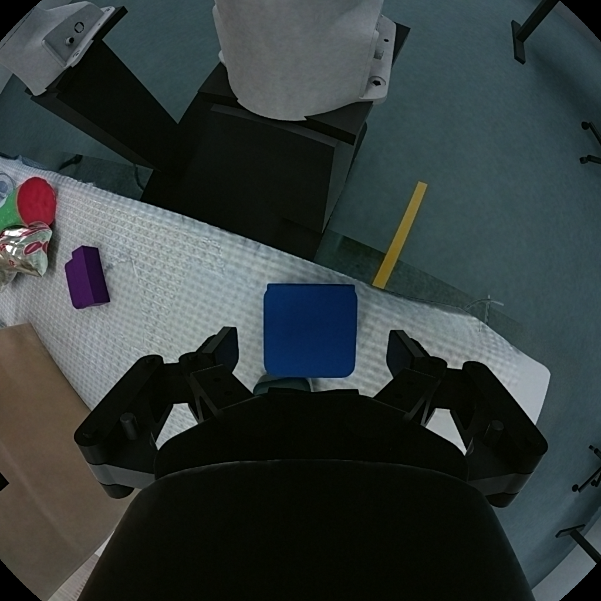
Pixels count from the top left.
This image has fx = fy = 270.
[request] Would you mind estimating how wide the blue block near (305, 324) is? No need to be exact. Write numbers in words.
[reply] six centimetres
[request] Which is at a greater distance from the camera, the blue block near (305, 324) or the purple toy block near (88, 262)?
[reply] the purple toy block
